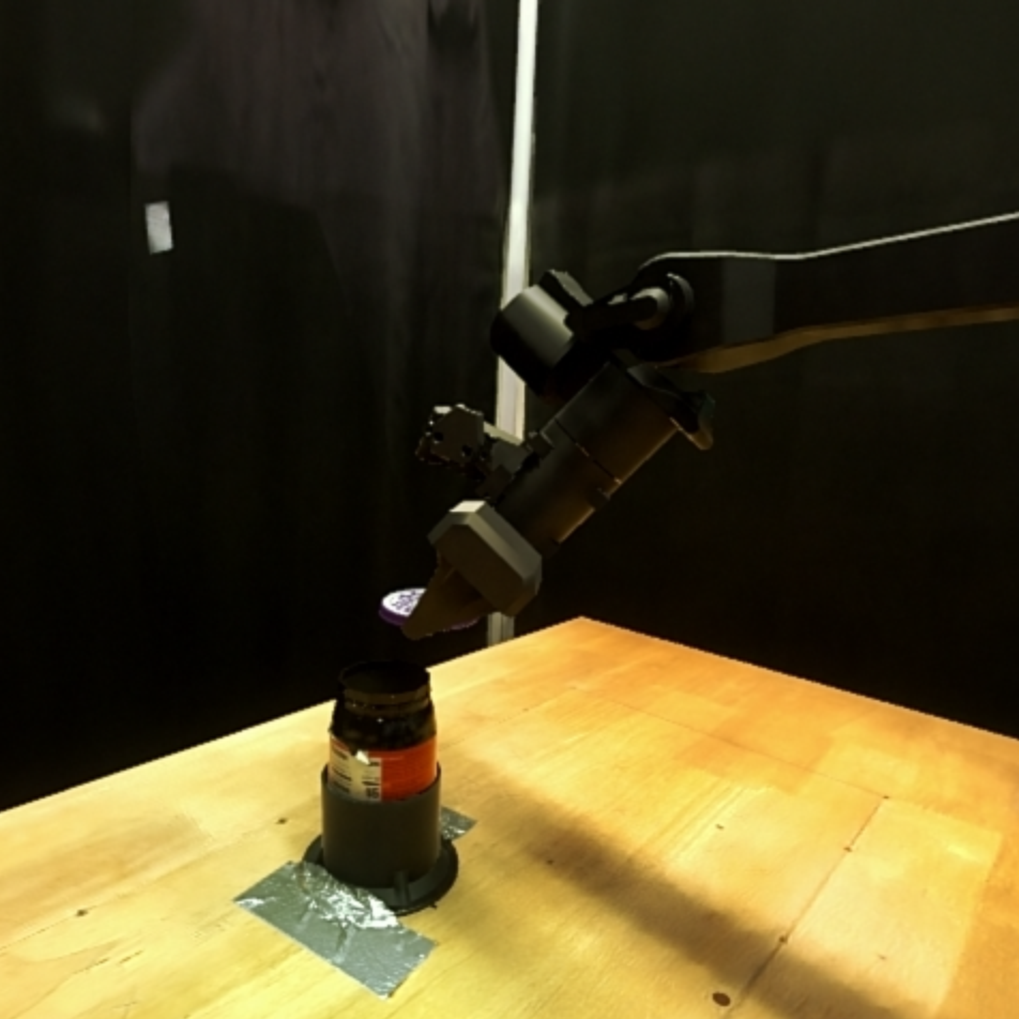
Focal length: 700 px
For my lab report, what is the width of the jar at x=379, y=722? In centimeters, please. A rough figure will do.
7 cm
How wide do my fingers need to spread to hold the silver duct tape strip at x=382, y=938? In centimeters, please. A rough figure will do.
4 cm
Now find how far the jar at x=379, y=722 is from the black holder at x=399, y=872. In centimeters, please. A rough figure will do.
10 cm
